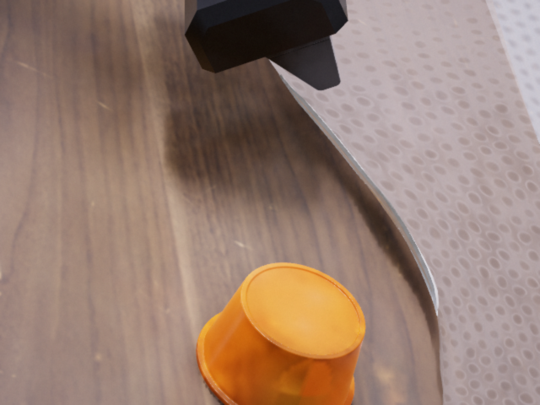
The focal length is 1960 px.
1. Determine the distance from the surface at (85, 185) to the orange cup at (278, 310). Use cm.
roughly 11.1 centimetres
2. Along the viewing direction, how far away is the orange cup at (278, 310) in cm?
roughly 70.9 centimetres
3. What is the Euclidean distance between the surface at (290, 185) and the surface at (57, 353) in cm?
roughly 15.5 centimetres
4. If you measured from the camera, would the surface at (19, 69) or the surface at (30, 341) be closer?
the surface at (30, 341)
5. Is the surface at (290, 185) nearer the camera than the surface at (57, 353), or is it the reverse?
the surface at (57, 353)
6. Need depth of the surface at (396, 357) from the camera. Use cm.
roughly 76.1 centimetres
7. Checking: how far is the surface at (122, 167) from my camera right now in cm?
roughly 79.1 centimetres
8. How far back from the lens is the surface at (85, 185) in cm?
roughly 77.6 centimetres
